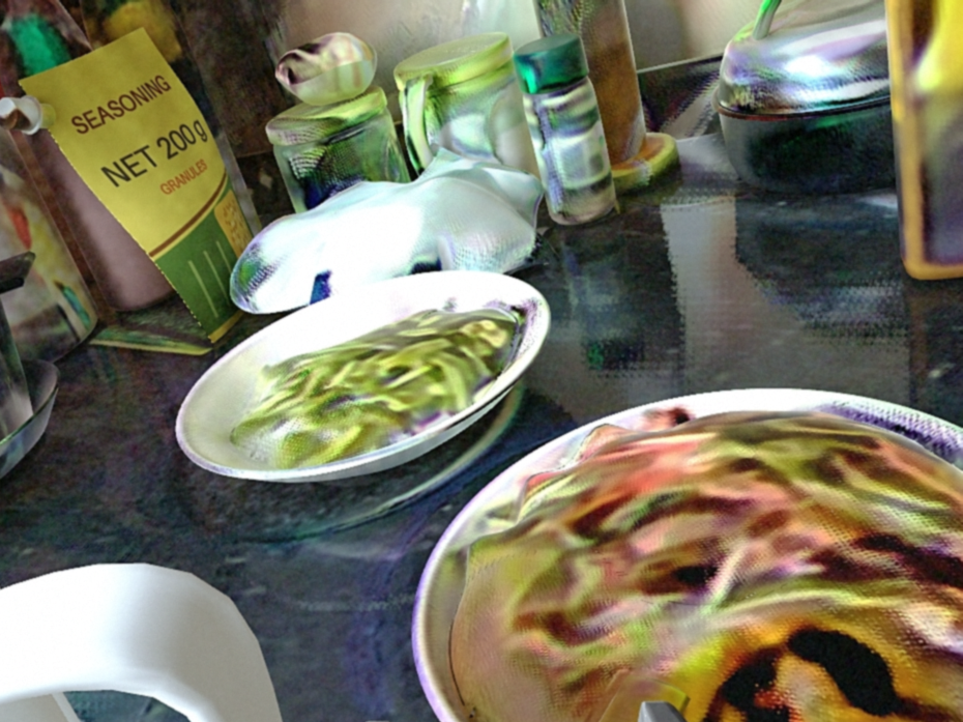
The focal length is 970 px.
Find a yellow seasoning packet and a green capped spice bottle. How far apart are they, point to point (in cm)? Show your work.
Yellow seasoning packet: pixel (170, 212), depth: about 60.7 cm
Green capped spice bottle: pixel (577, 114), depth: about 56.3 cm
Gap across the image: about 25.3 cm
Depth gap = 60.7 - 56.3 = 4.4 cm
Total distance = sqrt(gap across the image^2 + depth gap^2) = sqrt(25.3^2 + 4.4^2) = 25.7 cm
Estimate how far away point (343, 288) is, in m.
0.55
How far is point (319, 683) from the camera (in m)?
0.32
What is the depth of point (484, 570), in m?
0.28
